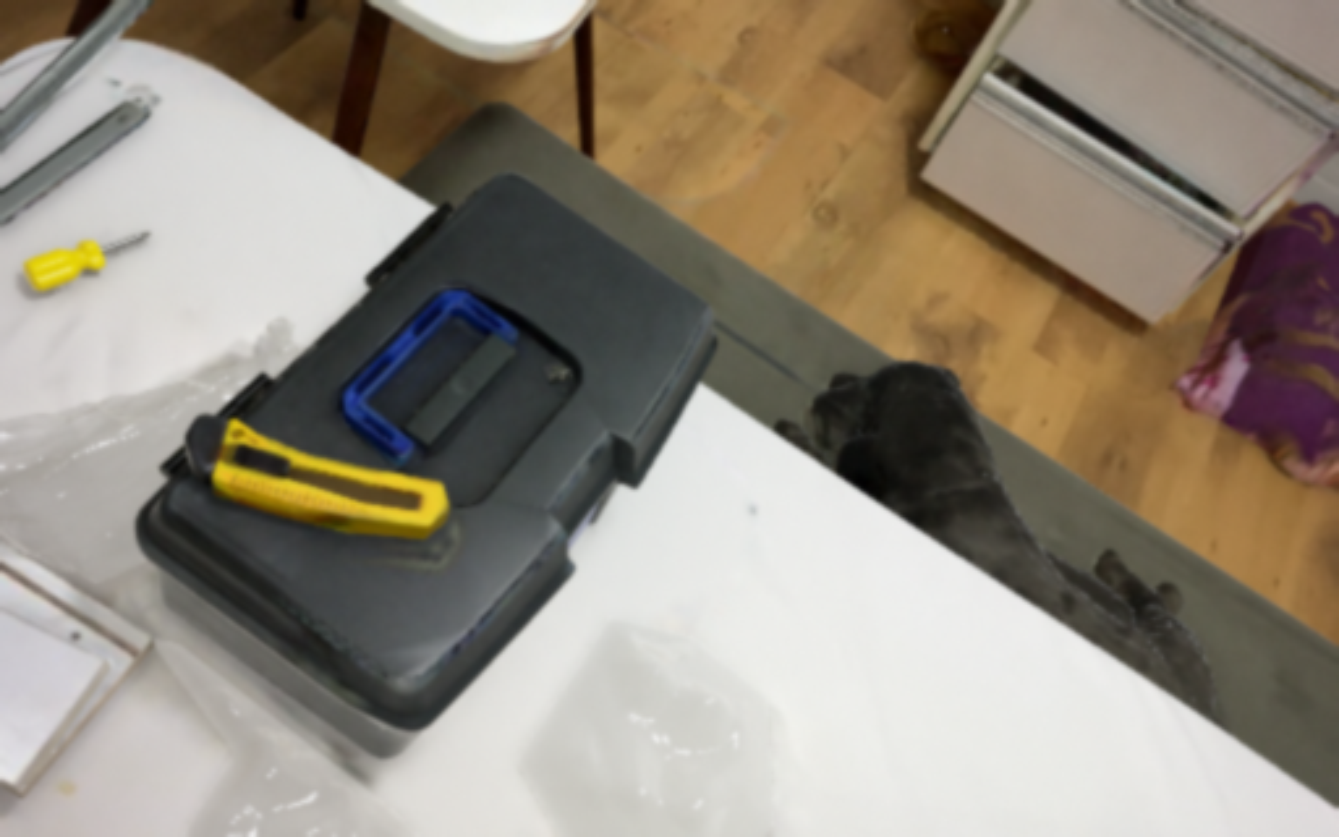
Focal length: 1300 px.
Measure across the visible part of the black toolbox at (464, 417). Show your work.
Real span ≈ 35.9 cm
Edges: (237, 658), (627, 247)
Apparent span = sqrt((627 - 237)^2 + (658 - 247)^2) = 567 px
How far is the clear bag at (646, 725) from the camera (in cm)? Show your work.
Real span ≈ 15.7 cm
Edges: (536, 725), (768, 725)
Apparent span = 768 - 536 = 232 px
Distance from the camera = focal length * real span / apparent span = 1300 * 15.7 / 232 = 88.0 cm
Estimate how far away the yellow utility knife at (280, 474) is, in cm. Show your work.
Real span ≈ 14.3 cm
Edges: (185, 445), (441, 524)
Apparent span = sqrt((441 - 185)^2 + (524 - 445)^2) = 268 px
Distance from the camera = focal length * real span / apparent span = 1300 * 14.3 / 268 = 69.4 cm
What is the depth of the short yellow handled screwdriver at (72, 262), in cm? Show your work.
Real span ≈ 8.7 cm
Edges: (26, 278), (148, 237)
Apparent span = sqrt((148 - 26)^2 + (278 - 237)^2) = 129 px
Distance from the camera = focal length * real span / apparent span = 1300 * 8.7 / 129 = 87.7 cm
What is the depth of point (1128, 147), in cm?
199.4
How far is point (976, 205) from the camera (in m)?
2.045
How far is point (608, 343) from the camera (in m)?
0.840
